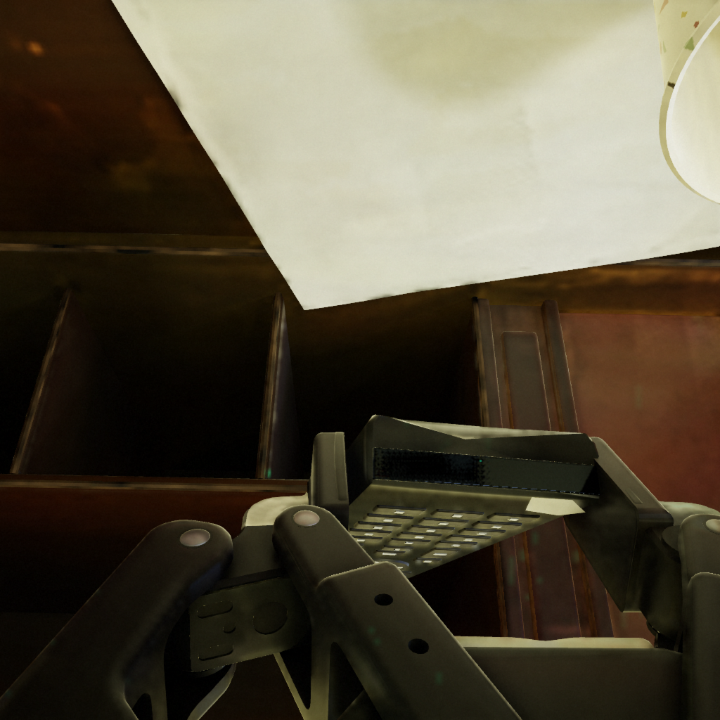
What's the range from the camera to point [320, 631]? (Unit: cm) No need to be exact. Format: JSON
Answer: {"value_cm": 10}
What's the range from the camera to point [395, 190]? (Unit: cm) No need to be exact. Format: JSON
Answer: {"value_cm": 34}
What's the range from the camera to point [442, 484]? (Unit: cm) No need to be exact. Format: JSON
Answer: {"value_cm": 14}
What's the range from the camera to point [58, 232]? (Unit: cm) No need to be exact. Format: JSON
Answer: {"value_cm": 37}
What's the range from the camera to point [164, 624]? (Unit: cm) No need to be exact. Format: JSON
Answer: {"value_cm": 10}
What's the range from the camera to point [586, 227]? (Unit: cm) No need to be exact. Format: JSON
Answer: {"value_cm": 35}
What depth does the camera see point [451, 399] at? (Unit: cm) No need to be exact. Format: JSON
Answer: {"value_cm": 49}
